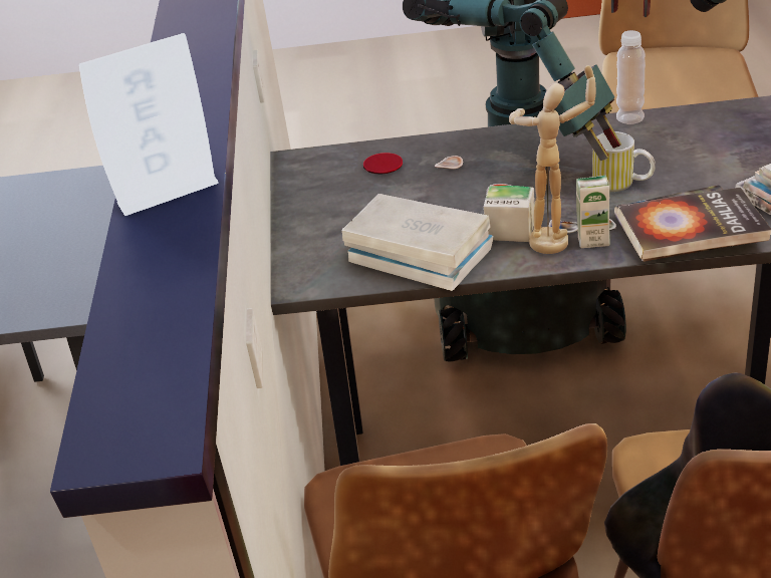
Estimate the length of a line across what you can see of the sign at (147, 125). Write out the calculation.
True span ~ 15.0 cm
Edges: (95, 141), (202, 110)
Apparent span = sqrt((202 - 95)**2 + (141 - 110)**2) = 111 px
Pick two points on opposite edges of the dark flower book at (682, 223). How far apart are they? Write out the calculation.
True span ~ 24.0 cm
Edges: (627, 232), (759, 212)
Apparent span = sqrt((759 - 627)**2 + (232 - 212)**2) = 134 px
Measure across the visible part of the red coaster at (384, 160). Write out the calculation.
True span ~ 8.4 cm
Edges: (363, 163), (402, 163)
Apparent span = 402 - 363 = 39 px
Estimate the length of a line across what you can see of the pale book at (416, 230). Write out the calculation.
True span ~ 23.6 cm
Edges: (354, 218), (476, 242)
Apparent span = sqrt((476 - 354)**2 + (242 - 218)**2) = 124 px
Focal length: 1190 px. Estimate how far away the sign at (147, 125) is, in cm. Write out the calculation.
Depth = focal length * true span / apparent span = 1190 * 15.0 / 111 = 160.8 cm
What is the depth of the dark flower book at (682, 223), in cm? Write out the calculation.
Depth = focal length * true span / apparent span = 1190 * 24.0 / 134 = 213.1 cm
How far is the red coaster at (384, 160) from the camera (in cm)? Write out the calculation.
Depth = focal length * true span / apparent span = 1190 * 8.4 / 39 = 256.3 cm
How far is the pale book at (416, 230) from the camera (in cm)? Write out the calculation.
Depth = focal length * true span / apparent span = 1190 * 23.6 / 124 = 226.5 cm
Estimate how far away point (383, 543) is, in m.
1.735
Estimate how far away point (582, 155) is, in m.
2.482
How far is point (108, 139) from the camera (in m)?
1.561
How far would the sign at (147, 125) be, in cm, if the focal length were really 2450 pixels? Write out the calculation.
Depth = focal length * true span / apparent span = 2450 * 15.0 / 111 = 331.1 cm
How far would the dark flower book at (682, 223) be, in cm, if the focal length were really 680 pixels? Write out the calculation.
Depth = focal length * true span / apparent span = 680 * 24.0 / 134 = 121.8 cm
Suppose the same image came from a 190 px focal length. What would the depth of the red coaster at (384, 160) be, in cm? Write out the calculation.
Depth = focal length * true span / apparent span = 190 * 8.4 / 39 = 40.9 cm
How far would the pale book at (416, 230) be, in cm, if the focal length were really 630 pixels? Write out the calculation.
Depth = focal length * true span / apparent span = 630 * 23.6 / 124 = 119.9 cm
